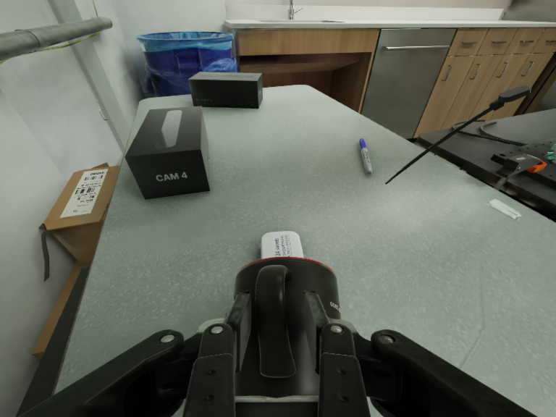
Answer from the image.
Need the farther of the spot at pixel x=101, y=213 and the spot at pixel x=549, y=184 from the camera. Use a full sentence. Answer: Seen from the camera, of the spot at pixel x=101, y=213 and the spot at pixel x=549, y=184 the further one is the spot at pixel x=101, y=213.
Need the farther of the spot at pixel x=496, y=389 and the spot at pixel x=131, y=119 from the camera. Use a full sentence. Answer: Seen from the camera, of the spot at pixel x=496, y=389 and the spot at pixel x=131, y=119 the further one is the spot at pixel x=131, y=119.
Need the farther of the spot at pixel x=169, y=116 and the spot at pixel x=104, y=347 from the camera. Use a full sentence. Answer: Seen from the camera, of the spot at pixel x=169, y=116 and the spot at pixel x=104, y=347 the further one is the spot at pixel x=169, y=116.
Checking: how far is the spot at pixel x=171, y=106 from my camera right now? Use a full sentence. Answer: Looking through the camera, the spot at pixel x=171, y=106 is about 70.6 centimeters away.
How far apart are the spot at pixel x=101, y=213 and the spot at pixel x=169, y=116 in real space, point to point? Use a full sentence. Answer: Measured point to point, the spot at pixel x=101, y=213 and the spot at pixel x=169, y=116 are 34.0 centimeters apart.
